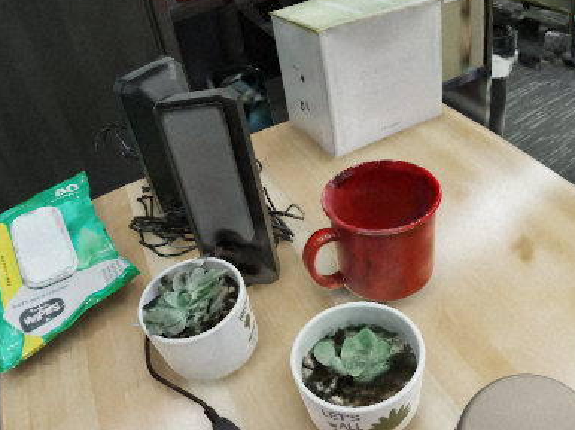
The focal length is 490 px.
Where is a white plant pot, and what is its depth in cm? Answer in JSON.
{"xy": [343, 350], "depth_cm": 29.5}
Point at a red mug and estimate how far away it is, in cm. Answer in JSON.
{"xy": [385, 255], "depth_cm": 34.4}
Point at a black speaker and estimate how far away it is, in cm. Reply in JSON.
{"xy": [219, 136], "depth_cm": 32.6}
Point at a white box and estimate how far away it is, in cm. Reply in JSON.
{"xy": [349, 90], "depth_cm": 49.9}
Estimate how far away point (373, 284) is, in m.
0.368
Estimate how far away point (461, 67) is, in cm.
124.2
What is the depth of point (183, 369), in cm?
33.6
